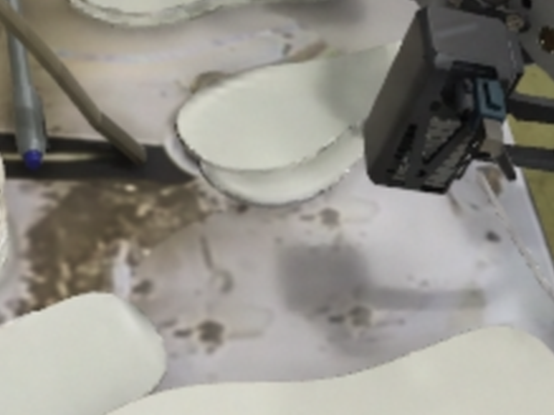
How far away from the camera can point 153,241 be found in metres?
0.448

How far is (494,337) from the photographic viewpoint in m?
0.373

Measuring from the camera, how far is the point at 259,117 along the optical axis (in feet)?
1.640

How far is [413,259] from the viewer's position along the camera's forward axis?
18.36 inches

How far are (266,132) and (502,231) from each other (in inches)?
5.18

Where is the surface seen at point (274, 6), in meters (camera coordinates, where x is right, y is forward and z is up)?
(-0.002, 0.585, 0.123)

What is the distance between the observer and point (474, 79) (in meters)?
0.305

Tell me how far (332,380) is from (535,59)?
0.158m

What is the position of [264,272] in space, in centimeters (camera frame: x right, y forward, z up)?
(-0.5, 44.7, -2.9)

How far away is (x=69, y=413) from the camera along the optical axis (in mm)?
359

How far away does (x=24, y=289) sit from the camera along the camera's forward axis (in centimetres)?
42.1

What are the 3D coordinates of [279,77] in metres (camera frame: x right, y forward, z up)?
(0.001, 0.524, 0.071)

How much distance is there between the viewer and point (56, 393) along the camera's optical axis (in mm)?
364

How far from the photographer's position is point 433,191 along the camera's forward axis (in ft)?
1.144

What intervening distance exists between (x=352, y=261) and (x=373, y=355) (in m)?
0.051

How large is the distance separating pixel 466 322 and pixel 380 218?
0.228 ft
